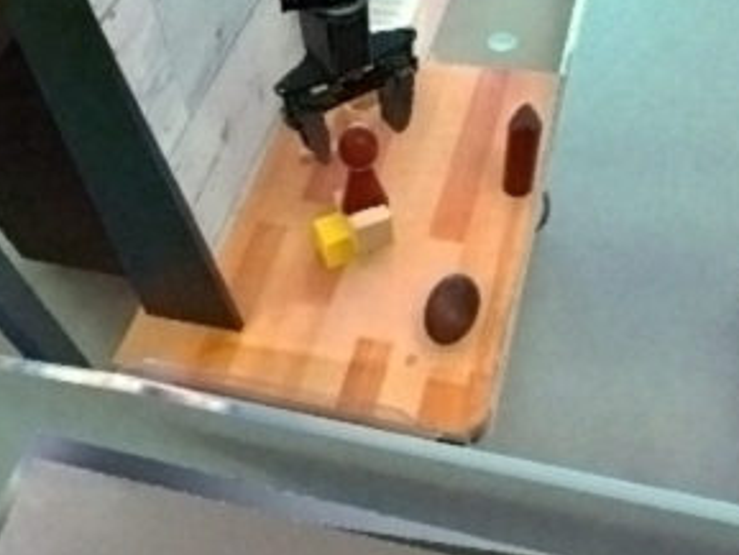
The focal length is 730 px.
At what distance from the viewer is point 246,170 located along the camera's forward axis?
658 mm

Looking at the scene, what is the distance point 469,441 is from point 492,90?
1.197ft

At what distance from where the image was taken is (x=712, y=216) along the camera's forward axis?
1.311 m

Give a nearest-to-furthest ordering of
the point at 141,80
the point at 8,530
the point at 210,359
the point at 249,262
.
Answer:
the point at 8,530
the point at 141,80
the point at 210,359
the point at 249,262

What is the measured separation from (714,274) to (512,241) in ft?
2.529

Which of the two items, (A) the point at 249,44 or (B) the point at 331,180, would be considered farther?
(B) the point at 331,180

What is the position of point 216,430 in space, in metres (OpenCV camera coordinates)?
(-0.080, 0.080, 0.371)

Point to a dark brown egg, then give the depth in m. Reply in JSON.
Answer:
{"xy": [441, 315], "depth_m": 0.525}

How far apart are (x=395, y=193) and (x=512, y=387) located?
57.2cm

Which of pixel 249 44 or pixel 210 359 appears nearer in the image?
pixel 210 359

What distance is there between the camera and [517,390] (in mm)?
1126

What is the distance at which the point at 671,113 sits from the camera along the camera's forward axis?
147.7 cm

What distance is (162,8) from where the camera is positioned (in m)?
0.495

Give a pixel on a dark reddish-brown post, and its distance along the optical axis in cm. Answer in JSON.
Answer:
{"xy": [530, 121], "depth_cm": 58.4}

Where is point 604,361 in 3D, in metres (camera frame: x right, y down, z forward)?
(0.367, 0.134, 1.146)

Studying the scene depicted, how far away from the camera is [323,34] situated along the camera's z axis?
462 millimetres

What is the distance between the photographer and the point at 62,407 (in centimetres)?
41.4

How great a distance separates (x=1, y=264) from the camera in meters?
0.705

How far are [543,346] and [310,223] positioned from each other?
25.41 inches
